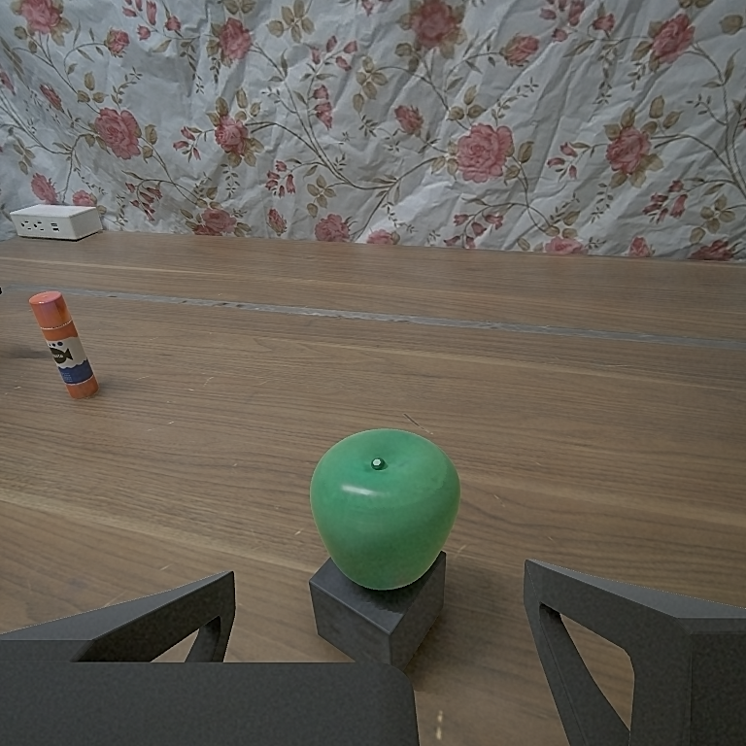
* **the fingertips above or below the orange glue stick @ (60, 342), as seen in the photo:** below
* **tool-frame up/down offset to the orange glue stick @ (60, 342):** 5 centimeters up
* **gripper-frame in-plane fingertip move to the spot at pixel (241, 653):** 8 centimeters left; 11 centimeters down
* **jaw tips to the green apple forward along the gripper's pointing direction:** 6 centimeters
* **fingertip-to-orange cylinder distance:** 44 centimeters
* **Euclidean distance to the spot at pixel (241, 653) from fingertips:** 18 centimeters
